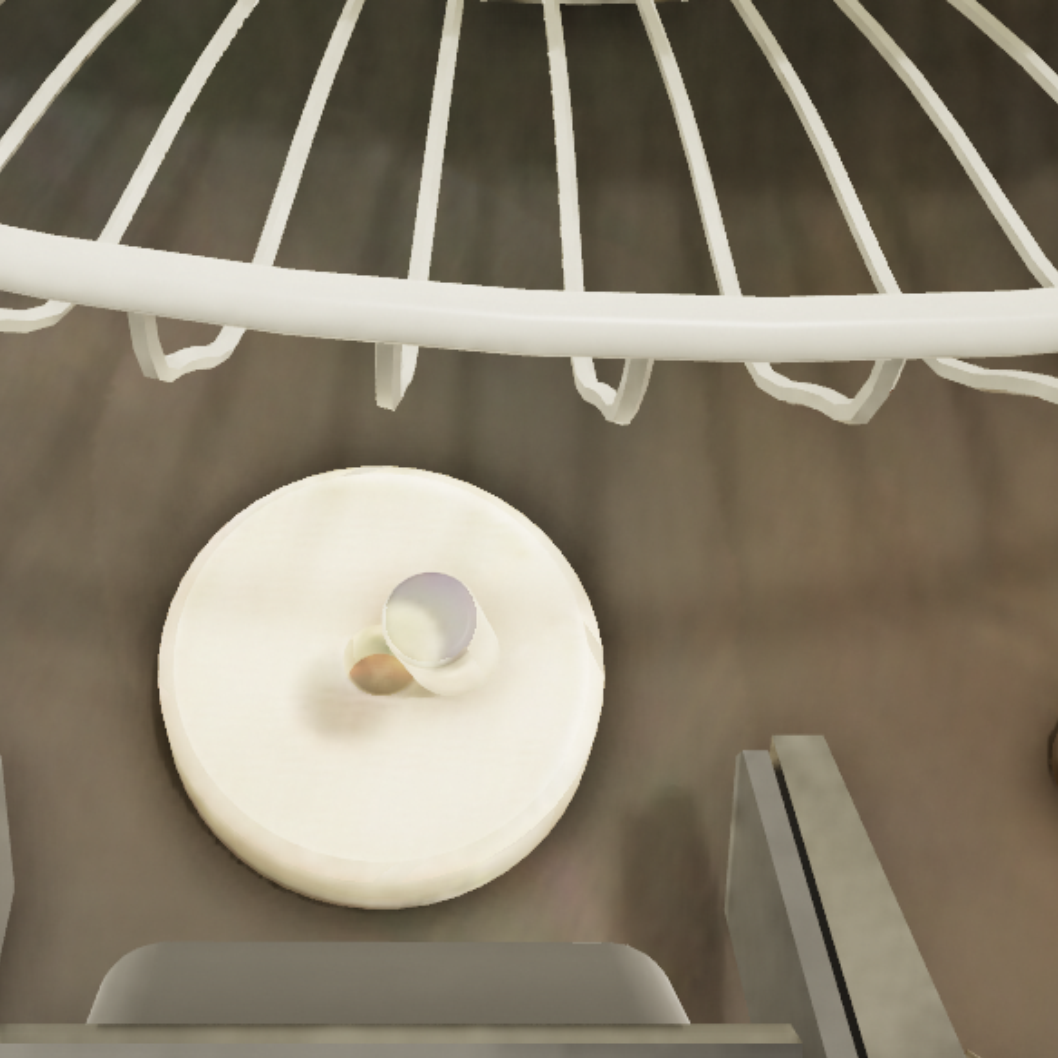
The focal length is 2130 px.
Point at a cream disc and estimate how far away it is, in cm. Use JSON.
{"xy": [435, 658], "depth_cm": 17.9}
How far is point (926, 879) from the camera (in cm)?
20.0
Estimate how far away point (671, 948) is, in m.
0.20
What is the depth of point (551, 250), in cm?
22.7
